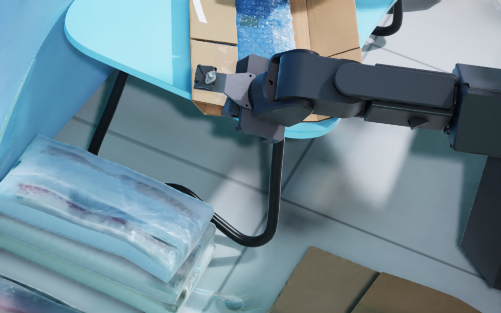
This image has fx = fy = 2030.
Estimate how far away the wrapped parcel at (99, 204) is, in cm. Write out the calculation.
Physical size ~ 27.6 cm
Edge pixels: (11, 168), (196, 245)
Size in the image = sqrt((196 - 11)**2 + (245 - 168)**2) = 200 px
Depth = focal length * physical size / size in the image = 2030 * 27.6 / 200 = 280.1 cm
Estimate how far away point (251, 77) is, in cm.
255.3
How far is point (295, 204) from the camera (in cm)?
292.8
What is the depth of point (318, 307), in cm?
275.0
